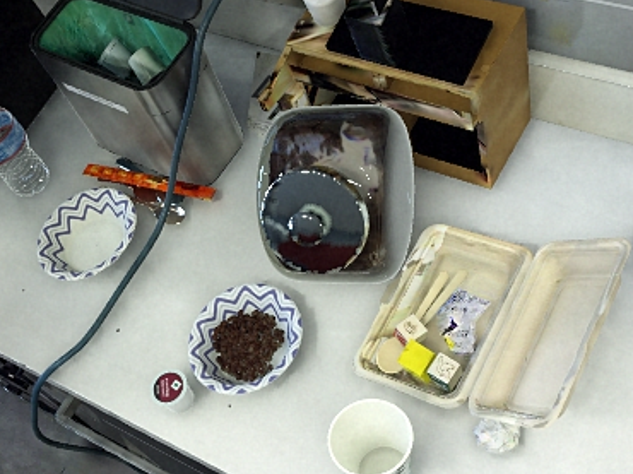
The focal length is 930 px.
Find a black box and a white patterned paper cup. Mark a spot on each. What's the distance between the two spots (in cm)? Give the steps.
Black box: at (372, 33), depth ≈ 99.6 cm
White patterned paper cup: at (382, 469), depth ≈ 105.6 cm
Difference in the image plane ≈ 47.6 cm
Depth difference = 105.6 − 99.6 = 6.0 cm
Distance = √(difference in the image plane² + depth difference²) = √(47.6² + 6.0²) = 48.0 cm
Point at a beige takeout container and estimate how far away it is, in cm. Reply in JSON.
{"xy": [524, 353], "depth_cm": 104.1}
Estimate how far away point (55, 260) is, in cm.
130.8
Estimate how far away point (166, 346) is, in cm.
122.3
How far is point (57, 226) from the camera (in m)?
1.33
